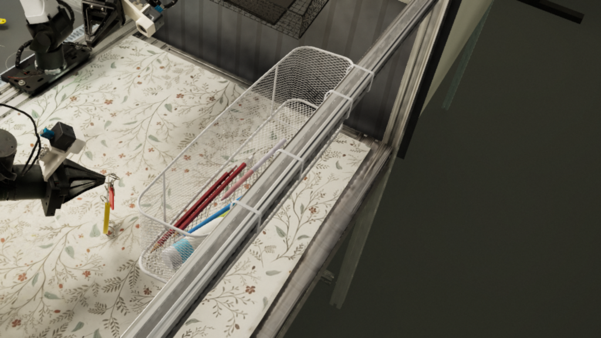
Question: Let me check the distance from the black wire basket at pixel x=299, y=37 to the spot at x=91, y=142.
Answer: 0.499 m.

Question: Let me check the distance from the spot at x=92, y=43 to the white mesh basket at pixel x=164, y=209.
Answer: 0.571 m.

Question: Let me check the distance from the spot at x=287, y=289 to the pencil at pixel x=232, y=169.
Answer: 0.388 m.

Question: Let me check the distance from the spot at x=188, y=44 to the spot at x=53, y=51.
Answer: 0.372 m.

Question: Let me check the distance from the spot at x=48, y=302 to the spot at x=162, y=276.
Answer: 0.196 m.

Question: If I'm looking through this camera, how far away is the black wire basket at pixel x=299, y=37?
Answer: 1.275 m.

